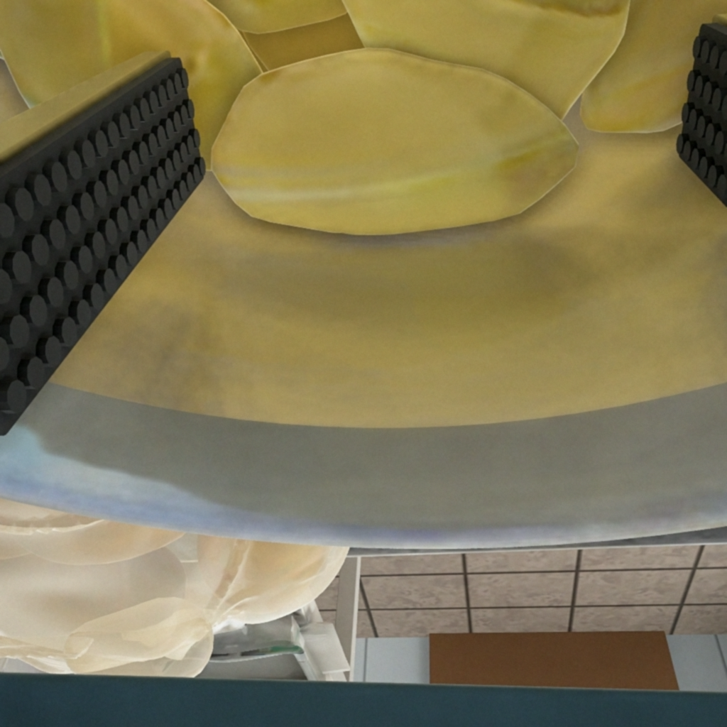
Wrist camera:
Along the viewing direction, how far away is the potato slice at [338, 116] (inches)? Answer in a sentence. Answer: Looking through the camera, the potato slice at [338, 116] is about 5.1 in away.
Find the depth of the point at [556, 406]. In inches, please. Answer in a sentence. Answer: The point at [556, 406] is at a depth of 4.4 in.
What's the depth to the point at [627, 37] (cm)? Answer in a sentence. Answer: The distance from the camera to the point at [627, 37] is 12.5 cm.
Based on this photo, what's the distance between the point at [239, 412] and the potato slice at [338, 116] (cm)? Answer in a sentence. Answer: The vector from the point at [239, 412] to the potato slice at [338, 116] has a length of 5.7 cm.
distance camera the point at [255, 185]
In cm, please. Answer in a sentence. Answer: The camera sees the point at [255, 185] at a depth of 14.2 cm.
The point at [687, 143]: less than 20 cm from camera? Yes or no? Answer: yes
